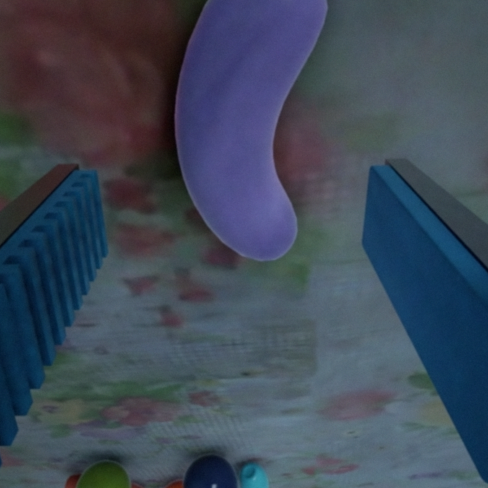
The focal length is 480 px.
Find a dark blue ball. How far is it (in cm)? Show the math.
Location: (214, 478)
Edge pixels: (182, 485), (238, 485)
Size in pixels = 238 − 182 = 56 px
Real size ≈ 3.2 cm
Depth = focal length × real size ÷ size in pixels = 480 × 3.2 ÷ 56 = 27.4 cm
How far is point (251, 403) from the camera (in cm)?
23.1
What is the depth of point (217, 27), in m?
0.071
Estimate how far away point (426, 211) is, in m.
0.064
